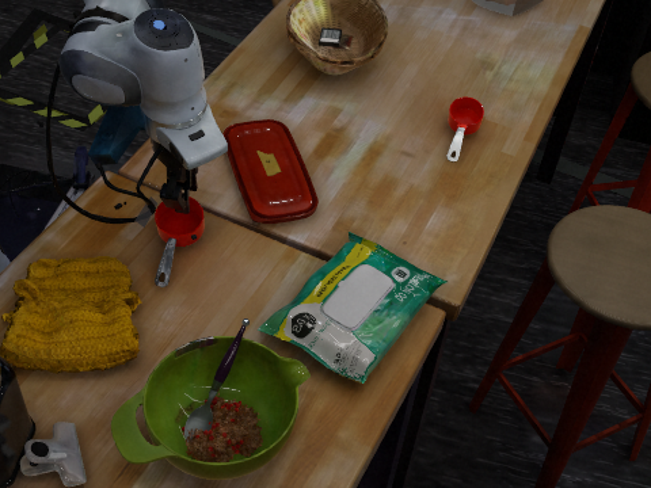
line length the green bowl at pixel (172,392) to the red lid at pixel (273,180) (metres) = 0.4
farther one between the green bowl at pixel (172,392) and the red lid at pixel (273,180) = red lid
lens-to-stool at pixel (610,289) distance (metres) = 1.9
